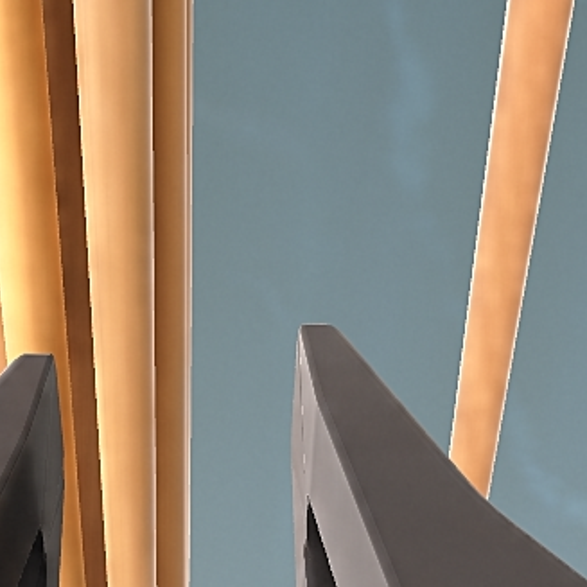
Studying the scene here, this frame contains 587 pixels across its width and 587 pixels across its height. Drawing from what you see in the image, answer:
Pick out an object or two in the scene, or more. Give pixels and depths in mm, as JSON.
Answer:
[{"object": "chopstick", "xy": [544, 35], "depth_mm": 140}]

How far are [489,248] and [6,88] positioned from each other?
6.7 cm

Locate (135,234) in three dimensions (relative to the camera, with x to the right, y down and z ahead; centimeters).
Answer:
(-1.6, -0.6, 12.6)

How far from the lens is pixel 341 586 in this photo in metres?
0.079

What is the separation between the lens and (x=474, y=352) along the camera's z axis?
6.62 inches

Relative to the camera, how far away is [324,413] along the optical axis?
0.085 meters

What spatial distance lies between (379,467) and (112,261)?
5.7 centimetres

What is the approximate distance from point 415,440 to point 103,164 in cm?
5.2

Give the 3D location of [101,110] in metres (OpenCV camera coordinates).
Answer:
(-0.018, -0.017, 0.117)

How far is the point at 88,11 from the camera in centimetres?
11.1

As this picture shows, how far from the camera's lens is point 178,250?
0.137m

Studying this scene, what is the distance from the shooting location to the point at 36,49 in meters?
0.115

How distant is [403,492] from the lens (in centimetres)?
7.4

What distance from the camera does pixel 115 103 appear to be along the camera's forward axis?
0.117 metres
